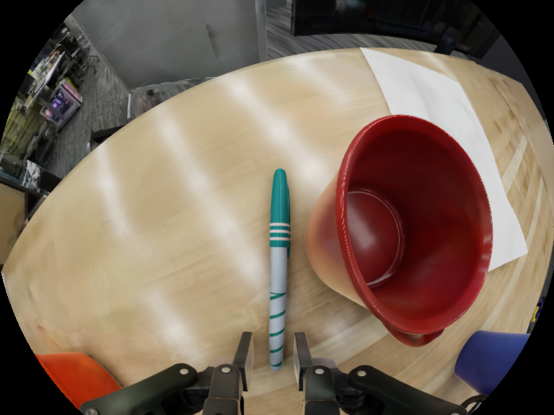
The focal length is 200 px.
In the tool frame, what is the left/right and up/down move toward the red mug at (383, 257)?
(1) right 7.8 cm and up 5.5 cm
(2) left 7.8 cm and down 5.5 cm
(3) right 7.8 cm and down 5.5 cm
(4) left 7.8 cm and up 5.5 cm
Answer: 1
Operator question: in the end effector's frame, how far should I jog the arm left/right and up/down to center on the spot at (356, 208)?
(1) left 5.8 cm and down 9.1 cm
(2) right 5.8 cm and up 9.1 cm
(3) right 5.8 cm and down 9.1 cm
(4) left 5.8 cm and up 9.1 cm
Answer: 2
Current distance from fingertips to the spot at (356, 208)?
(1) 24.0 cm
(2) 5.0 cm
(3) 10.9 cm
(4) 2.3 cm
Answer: 3
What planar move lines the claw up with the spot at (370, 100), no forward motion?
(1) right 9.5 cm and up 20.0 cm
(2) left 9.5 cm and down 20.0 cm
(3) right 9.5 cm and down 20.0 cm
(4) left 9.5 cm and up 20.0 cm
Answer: 1
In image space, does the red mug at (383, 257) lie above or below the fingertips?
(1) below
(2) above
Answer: 2
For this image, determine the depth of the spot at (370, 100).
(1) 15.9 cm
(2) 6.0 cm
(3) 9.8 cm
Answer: 1
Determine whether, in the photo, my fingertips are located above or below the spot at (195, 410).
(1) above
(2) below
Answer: 1
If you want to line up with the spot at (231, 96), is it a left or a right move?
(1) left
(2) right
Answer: 1
